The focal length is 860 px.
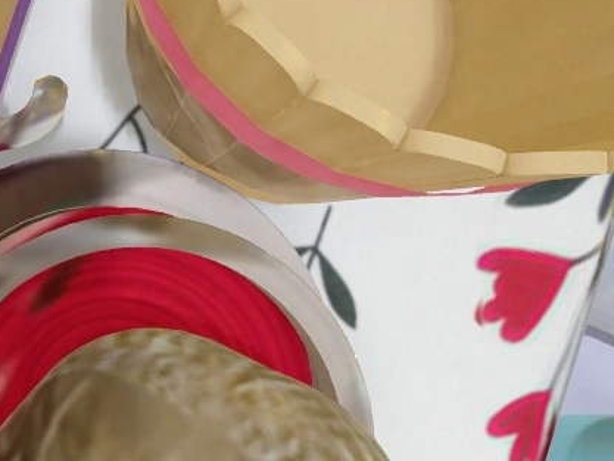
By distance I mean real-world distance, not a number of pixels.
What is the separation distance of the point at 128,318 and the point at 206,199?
0.092 ft

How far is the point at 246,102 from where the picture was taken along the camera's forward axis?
9.2 cm

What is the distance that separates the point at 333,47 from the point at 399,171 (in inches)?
3.95

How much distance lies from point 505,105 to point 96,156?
0.243 feet

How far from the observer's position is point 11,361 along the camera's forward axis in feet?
0.495

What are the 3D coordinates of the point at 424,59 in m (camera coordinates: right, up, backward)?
(0.024, 0.036, -0.189)

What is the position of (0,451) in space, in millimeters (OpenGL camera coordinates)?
(-36, -26, -98)

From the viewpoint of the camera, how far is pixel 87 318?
0.154 metres

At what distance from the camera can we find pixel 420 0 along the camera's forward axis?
189 mm

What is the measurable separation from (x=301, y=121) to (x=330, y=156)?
1.0 centimetres

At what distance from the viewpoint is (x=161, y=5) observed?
9.5 centimetres

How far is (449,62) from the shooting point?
190mm

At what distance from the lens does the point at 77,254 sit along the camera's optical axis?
14.1 centimetres

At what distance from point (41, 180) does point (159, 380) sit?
7.6cm

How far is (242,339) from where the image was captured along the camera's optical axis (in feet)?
0.525

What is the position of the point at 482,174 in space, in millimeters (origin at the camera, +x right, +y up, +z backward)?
(15, 5, -80)

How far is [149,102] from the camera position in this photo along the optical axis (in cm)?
15.9
